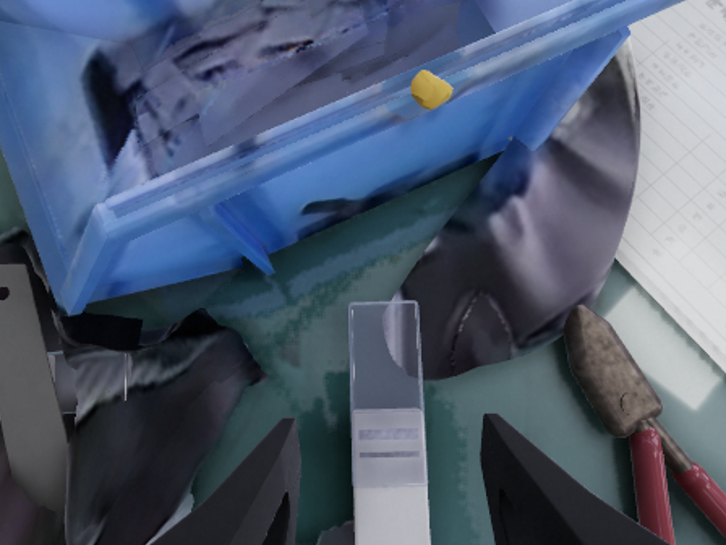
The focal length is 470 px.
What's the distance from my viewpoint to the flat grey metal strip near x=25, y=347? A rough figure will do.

15 centimetres.

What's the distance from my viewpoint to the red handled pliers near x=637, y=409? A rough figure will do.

14 centimetres.

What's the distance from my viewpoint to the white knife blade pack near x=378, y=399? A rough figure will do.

14 centimetres.

